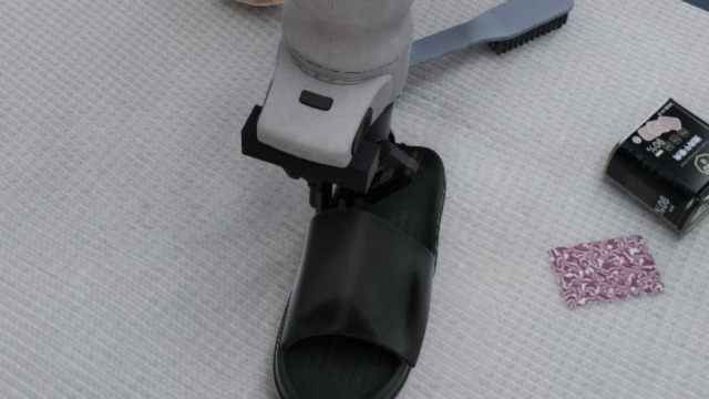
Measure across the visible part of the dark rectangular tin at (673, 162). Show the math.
True span ≈ 9.4 cm
Edges: (643, 202), (706, 122)
Span in the image = √((706 - 643)² + (202 - 122)²) = 102 px
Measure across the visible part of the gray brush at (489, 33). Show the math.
True span ≈ 4.4 cm
Edges: (481, 13), (499, 55)
Span in the image = √((499 - 481)² + (55 - 13)²) = 46 px
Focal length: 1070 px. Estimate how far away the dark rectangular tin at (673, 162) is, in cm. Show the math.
Distance from the camera = focal length × true span / span in the image = 1070 × 9.4 / 102 = 98.6 cm
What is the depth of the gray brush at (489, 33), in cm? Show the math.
Distance from the camera = focal length × true span / span in the image = 1070 × 4.4 / 46 = 102.3 cm
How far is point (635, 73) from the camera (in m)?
1.052
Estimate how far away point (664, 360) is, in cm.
87.4
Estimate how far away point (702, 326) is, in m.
0.894
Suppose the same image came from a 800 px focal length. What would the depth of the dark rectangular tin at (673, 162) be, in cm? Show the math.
Distance from the camera = focal length × true span / span in the image = 800 × 9.4 / 102 = 73.7 cm
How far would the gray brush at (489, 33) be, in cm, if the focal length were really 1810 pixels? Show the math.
Distance from the camera = focal length × true span / span in the image = 1810 × 4.4 / 46 = 173.1 cm
